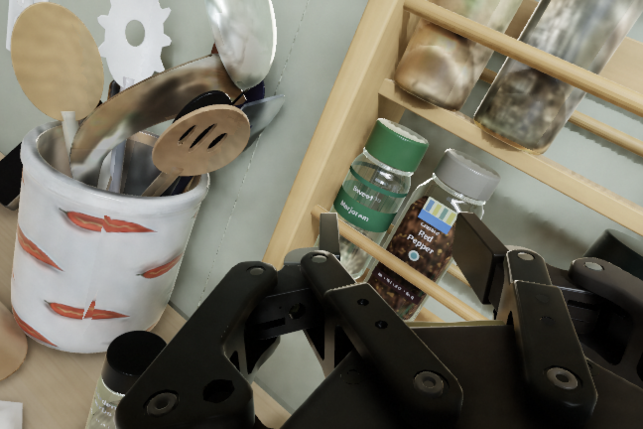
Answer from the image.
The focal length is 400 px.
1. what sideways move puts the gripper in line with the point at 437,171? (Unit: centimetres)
3.6cm to the right or so.
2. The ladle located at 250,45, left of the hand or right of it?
Should be left.
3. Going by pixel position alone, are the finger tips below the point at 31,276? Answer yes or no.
No.
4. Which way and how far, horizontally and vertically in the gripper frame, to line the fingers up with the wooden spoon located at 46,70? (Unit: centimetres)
The gripper should go 22.7cm to the left and 5.7cm up.
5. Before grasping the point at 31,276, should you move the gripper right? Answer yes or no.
no
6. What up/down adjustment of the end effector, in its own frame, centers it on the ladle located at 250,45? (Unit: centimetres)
The up/down move of the end effector in its own frame that lines it up with the ladle located at 250,45 is 7.4cm up.
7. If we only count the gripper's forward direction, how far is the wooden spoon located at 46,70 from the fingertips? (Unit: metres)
Estimated 0.163m.
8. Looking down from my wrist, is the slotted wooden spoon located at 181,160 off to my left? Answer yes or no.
yes
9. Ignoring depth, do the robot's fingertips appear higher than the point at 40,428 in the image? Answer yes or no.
Yes.
